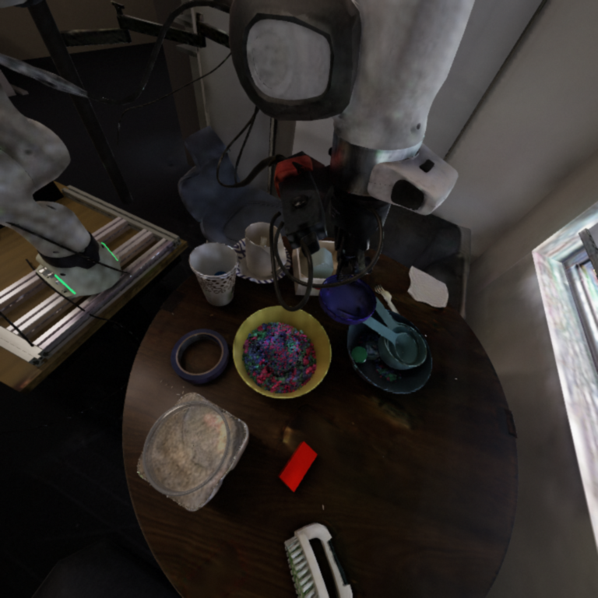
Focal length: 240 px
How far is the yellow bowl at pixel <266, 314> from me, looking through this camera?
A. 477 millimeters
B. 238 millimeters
A
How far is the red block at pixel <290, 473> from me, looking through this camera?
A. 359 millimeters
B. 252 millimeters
A
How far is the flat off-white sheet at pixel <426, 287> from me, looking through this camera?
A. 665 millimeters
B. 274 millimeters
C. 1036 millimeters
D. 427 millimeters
A
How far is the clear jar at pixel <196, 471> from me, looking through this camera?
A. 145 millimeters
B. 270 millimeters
B
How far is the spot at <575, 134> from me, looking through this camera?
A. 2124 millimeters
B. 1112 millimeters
B
